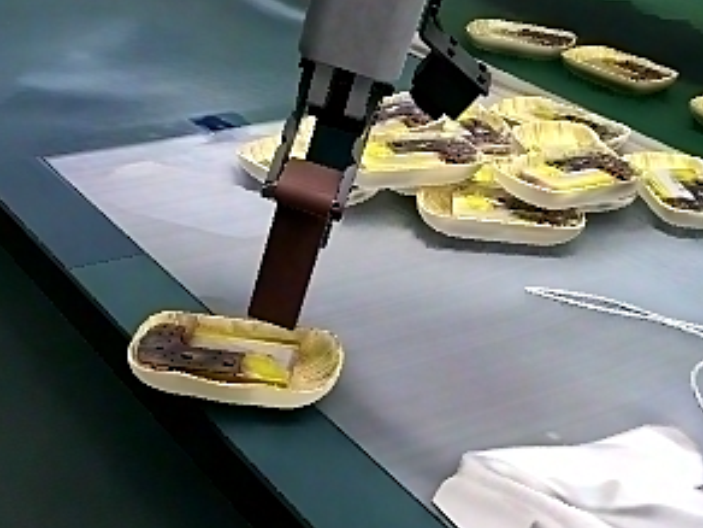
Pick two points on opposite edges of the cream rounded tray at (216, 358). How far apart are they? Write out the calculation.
Real size ≈ 9.8 cm
Edges: (127, 347), (339, 374)
Apparent size = √((339 − 127)² + (374 − 347)²) = 214 px
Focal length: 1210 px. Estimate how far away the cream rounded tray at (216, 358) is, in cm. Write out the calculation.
Distance from the camera = focal length × real size ÷ apparent size = 1210 × 9.8 ÷ 214 = 55.4 cm
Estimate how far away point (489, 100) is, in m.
0.949
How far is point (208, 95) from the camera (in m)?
0.928
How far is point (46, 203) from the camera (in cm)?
73.8
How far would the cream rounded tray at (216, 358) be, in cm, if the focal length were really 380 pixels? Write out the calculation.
Distance from the camera = focal length × real size ÷ apparent size = 380 × 9.8 ÷ 214 = 17.4 cm
